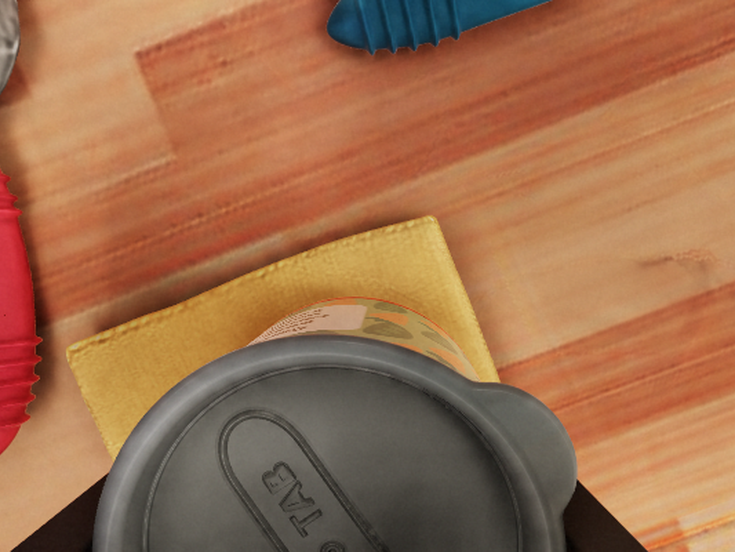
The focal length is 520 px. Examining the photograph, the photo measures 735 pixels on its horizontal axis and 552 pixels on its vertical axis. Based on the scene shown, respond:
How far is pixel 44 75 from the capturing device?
149mm

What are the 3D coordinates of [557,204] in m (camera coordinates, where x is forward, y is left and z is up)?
(0.146, -0.054, 0.020)

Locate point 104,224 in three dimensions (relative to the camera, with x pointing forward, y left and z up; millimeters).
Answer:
(152, 75, 15)

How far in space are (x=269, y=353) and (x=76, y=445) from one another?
121 mm

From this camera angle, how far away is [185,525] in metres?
0.080

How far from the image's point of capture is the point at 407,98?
0.146m

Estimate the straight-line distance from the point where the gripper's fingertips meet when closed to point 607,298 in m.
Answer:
0.092

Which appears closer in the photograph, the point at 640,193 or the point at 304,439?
the point at 304,439

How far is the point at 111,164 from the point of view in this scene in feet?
0.495

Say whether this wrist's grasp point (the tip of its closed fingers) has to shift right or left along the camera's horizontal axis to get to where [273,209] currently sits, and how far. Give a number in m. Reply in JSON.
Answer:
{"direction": "left", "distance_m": 0.020}

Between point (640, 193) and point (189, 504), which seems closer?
point (189, 504)

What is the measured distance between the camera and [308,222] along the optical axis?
150 millimetres

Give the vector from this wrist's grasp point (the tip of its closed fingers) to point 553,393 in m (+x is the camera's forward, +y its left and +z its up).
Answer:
(0.047, -0.061, 0.001)

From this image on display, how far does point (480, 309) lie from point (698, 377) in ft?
0.219

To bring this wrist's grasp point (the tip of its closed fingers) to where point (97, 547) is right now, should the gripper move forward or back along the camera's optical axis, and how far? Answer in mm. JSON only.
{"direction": "back", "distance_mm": 30}

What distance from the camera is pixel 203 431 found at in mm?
78

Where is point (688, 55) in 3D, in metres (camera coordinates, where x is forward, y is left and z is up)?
(0.141, -0.089, 0.061)

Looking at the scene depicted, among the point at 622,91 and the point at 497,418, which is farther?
the point at 622,91

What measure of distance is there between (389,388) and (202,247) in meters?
0.094

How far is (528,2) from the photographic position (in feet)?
0.421

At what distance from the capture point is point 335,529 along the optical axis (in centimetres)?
7.8

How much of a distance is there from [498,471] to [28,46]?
163 millimetres

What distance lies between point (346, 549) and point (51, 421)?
121 millimetres

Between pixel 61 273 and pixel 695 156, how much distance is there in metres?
0.184

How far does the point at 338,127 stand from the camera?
0.483 feet
